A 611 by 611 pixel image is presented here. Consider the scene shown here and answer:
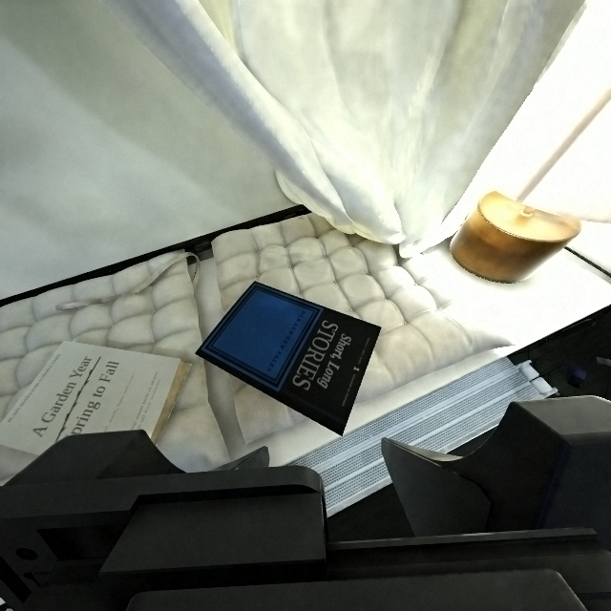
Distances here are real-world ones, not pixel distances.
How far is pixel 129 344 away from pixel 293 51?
1.425 ft

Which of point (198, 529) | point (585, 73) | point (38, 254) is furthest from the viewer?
point (38, 254)

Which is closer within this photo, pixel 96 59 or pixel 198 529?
pixel 198 529

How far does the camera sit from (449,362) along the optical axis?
1.070 feet

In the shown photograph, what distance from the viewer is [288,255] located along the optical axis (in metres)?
0.447

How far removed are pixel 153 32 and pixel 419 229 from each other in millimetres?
372

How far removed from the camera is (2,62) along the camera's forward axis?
0.240m

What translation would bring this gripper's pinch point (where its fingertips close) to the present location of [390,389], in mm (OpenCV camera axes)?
(110, 28, 172)

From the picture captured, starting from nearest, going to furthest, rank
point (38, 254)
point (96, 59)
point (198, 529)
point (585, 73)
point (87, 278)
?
point (198, 529) → point (585, 73) → point (96, 59) → point (38, 254) → point (87, 278)

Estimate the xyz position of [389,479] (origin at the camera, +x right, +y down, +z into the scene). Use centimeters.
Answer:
(17.3, 35.6, 44.5)

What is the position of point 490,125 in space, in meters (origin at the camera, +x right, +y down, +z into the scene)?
(0.218, -0.212, 0.257)

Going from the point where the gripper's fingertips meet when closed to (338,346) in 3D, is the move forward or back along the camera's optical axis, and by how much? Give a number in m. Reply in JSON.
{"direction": "forward", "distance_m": 0.146}

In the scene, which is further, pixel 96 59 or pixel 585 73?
pixel 96 59

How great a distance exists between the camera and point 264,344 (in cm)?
29.7

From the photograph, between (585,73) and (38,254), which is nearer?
(585,73)

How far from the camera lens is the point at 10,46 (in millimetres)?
235

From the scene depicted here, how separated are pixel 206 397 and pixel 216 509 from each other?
32.9 cm

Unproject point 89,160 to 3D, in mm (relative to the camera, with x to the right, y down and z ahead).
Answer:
(-323, -216, 326)

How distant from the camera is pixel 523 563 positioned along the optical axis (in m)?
0.029

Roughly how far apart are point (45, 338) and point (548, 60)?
74.8 cm

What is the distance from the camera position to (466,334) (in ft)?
1.087

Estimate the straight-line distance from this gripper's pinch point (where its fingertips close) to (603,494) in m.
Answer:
0.123

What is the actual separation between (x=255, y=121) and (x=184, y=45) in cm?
5.1

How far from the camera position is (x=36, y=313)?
16.09 inches

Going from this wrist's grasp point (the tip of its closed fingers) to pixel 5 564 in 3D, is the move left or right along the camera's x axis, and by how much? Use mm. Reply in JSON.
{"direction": "left", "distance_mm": 66}

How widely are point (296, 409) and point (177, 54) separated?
0.303 metres

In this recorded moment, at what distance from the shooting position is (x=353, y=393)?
0.254 meters
